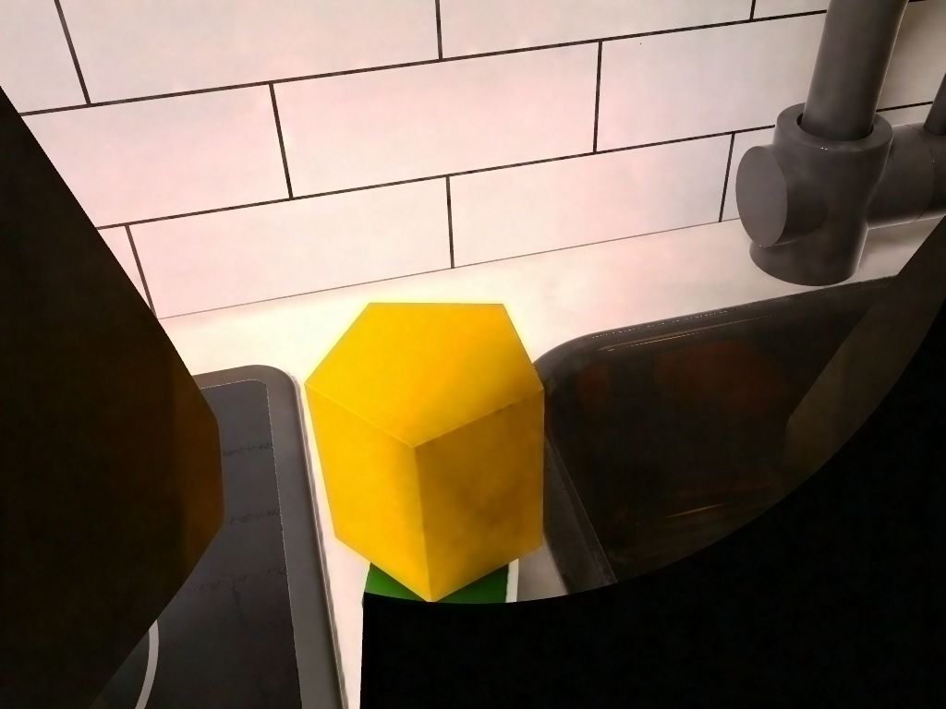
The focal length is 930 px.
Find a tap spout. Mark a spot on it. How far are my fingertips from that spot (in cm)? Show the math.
Where the fingertips would meet: at (502, 466), depth ≈ 10.1 cm
Tap spout: at (840, 70), depth ≈ 26.4 cm
Ahead = object depth − fingertip depth = 26.4 − 10.1 = 16.3 cm
Right of the fingertips ≈ 10.1 cm
Down from the fingertips ≈ -9.2 cm
Distance = √(ahead² + right² + down²) = √(16.3² + 10.1² + (-9.2)²) = 21.3 cm
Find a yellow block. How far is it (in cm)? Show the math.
Position in the image: (404, 392)
Edges: (406, 302), (464, 586)
Span in the image = √((464 − 406)² + (586 − 302)²) = 290 px
True span ≈ 5.2 cm
Depth = focal length × true span ÷ span in the image = 930 × 5.2 ÷ 290 = 16.7 cm
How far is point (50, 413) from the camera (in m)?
0.06
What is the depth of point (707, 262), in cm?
31.3
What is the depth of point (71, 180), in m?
0.27
